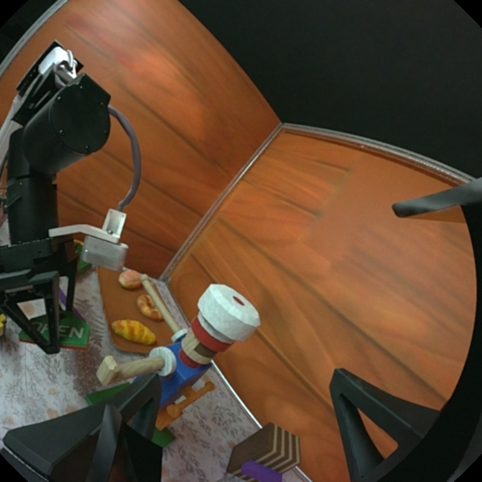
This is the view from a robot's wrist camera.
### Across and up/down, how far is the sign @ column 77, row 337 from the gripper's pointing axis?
To line the gripper up with the sign @ column 77, row 337 in its own frame, it should move 155 millimetres left and 32 millimetres down.

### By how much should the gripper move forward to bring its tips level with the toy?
For the fingertips to be even with the toy, the arm must advance 125 millimetres.

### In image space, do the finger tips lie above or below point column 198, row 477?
In the camera image, the finger tips are above point column 198, row 477.

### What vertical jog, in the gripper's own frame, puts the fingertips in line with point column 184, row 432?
The gripper's vertical error to point column 184, row 432, expressed in its own frame, is 370 millimetres down.

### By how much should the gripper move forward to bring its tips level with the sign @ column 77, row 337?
For the fingertips to be even with the sign @ column 77, row 337, the arm must advance 56 millimetres.

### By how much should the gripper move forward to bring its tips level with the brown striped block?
For the fingertips to be even with the brown striped block, the arm must advance 99 millimetres.

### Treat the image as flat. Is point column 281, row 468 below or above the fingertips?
Point column 281, row 468 appears below the fingertips in the image.

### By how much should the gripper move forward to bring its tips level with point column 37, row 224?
For the fingertips to be even with point column 37, row 224, the arm must advance 58 millimetres.

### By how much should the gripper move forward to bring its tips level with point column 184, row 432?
For the fingertips to be even with point column 184, row 432, the arm must advance 158 millimetres.

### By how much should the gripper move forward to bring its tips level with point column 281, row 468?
For the fingertips to be even with point column 281, row 468, the arm must advance 82 millimetres.

